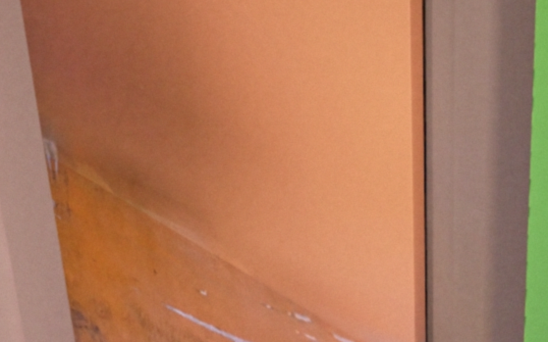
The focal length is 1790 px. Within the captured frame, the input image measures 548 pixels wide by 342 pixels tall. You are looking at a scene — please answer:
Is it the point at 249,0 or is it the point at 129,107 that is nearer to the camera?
the point at 249,0

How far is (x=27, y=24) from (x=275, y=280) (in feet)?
1.930

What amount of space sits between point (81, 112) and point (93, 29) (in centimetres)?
18.6

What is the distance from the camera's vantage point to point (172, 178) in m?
2.879

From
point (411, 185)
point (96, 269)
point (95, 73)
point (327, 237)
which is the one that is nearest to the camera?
point (411, 185)

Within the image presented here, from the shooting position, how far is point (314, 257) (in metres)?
2.738

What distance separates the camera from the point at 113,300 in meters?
3.173

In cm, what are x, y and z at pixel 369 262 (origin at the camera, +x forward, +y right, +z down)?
(265.8, 14.2, 13.6)

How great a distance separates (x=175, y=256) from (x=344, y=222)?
42.9 cm

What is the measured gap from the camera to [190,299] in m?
3.015

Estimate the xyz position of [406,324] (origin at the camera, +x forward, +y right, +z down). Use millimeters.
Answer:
(2674, 198, 231)

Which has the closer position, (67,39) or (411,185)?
(411,185)

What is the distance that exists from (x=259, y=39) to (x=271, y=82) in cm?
7.0

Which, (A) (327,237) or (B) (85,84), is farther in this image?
(B) (85,84)

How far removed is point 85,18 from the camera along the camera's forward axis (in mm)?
2819

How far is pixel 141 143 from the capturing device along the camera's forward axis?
2886 mm

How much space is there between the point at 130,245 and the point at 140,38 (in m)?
0.448

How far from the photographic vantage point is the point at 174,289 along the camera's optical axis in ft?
9.944

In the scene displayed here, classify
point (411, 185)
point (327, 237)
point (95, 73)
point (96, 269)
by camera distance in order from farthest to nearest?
point (96, 269) → point (95, 73) → point (327, 237) → point (411, 185)

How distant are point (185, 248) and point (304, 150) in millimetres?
407

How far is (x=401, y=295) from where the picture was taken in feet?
8.688

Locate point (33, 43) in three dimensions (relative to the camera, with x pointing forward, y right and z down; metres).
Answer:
(2.946, -0.394, -0.210)

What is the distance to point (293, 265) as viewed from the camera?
2.783 meters
